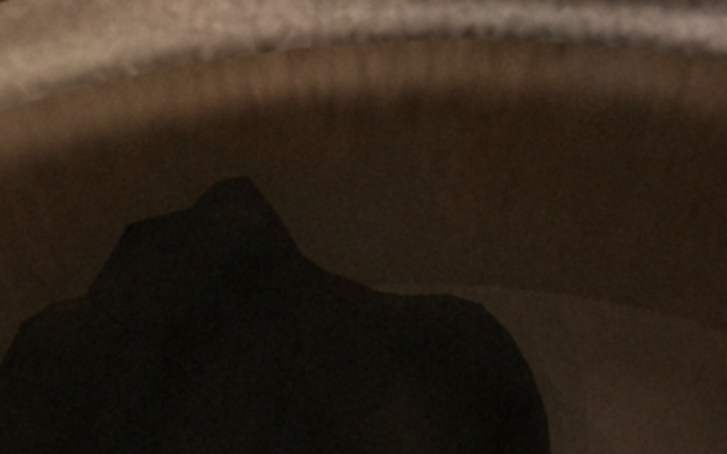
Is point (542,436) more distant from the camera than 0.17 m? No.
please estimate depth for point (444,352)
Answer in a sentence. Point (444,352) has a depth from the camera of 0.13 m.
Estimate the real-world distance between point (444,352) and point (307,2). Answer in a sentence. The direct distance between point (444,352) and point (307,2) works out to 0.05 m.
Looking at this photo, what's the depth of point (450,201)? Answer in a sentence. The camera sees point (450,201) at a depth of 0.16 m.
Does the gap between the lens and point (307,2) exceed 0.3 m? No.
